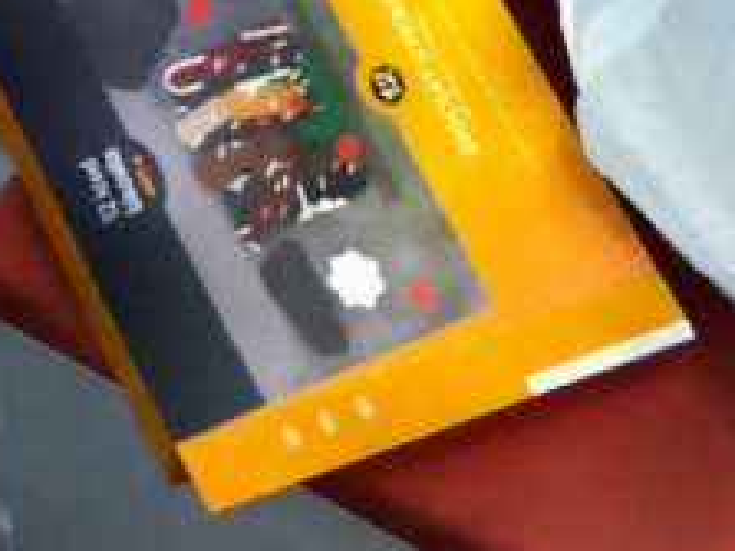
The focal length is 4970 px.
The depth of the surface at [268, 143] is 246 centimetres.
The camera's distance to the orange food box at [311, 120] comes out to 247 centimetres.
From where the picture was taken, the surface at [126, 371] is about 240 centimetres away.
The depth of the surface at [594, 377] is 243 centimetres.
